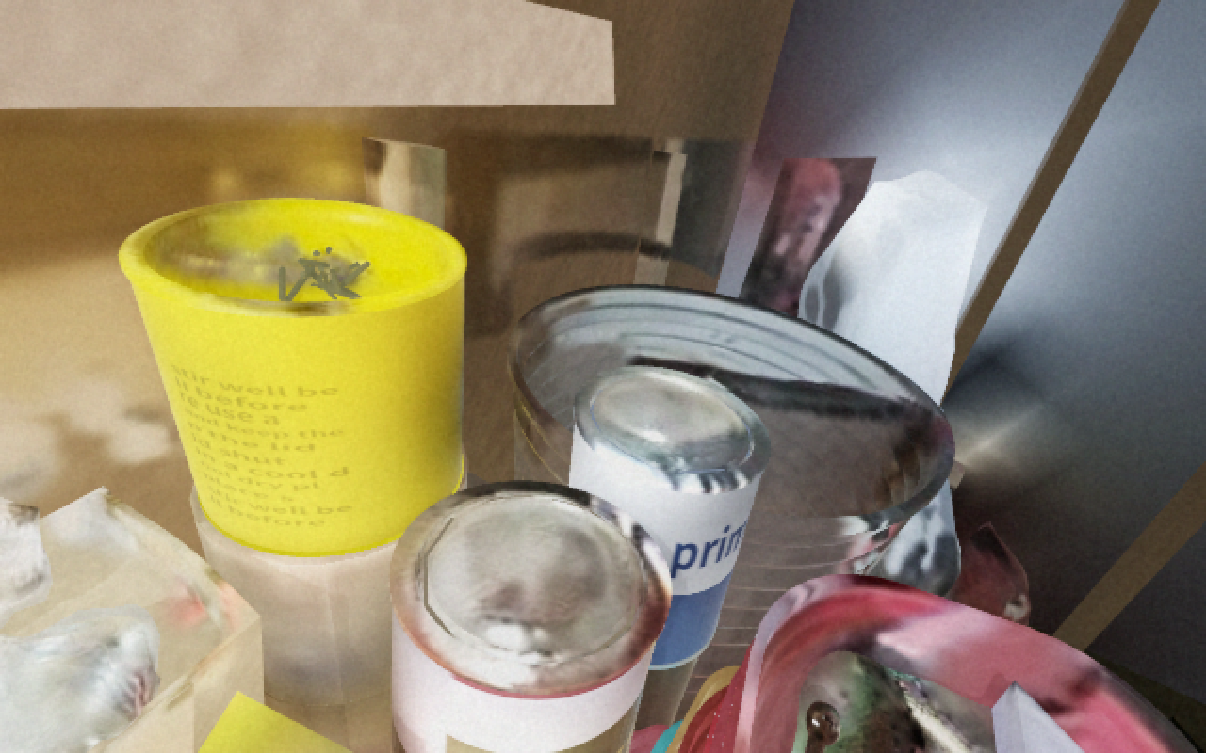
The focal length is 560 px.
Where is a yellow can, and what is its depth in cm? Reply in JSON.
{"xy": [270, 360], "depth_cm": 23.7}
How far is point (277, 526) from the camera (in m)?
0.288
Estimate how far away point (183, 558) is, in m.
0.263
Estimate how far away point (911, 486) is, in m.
0.402
